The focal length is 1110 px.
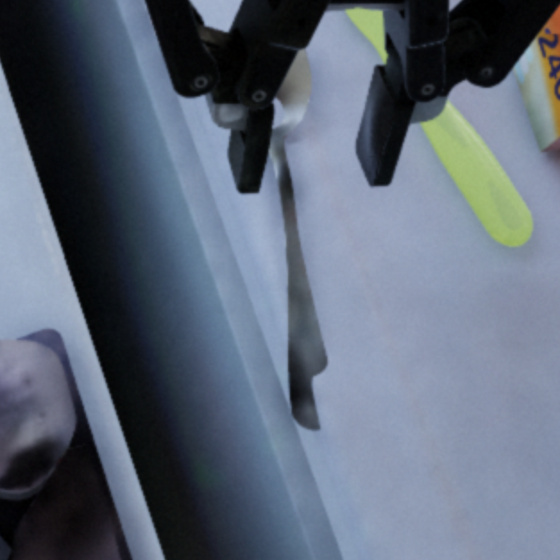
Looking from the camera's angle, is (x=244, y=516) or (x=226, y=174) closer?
(x=226, y=174)

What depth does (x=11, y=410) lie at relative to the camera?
1.127 feet

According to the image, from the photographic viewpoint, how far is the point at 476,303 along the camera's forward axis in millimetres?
439

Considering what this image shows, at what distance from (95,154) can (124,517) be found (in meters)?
0.287

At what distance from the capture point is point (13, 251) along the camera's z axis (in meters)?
0.402

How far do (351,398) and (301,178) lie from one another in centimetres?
8.7

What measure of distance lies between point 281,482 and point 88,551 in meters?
0.098

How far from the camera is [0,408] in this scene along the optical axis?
1.125 feet

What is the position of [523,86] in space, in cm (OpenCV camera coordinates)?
(10.2, -8.1, 46.6)

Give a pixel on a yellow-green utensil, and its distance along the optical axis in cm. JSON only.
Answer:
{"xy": [458, 136], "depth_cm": 44.9}

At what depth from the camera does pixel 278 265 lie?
42.1 centimetres

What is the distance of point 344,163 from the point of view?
44.2 centimetres

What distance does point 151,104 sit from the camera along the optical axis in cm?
46.4

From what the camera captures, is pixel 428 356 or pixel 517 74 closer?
pixel 428 356

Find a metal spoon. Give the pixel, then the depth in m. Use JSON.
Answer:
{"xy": [310, 355], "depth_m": 0.414}

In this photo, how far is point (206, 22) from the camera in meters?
0.441

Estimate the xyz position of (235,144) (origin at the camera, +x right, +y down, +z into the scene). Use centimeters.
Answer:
(-1.5, -4.5, 36.4)

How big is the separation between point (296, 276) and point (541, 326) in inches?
4.02

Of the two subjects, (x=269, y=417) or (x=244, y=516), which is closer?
(x=269, y=417)
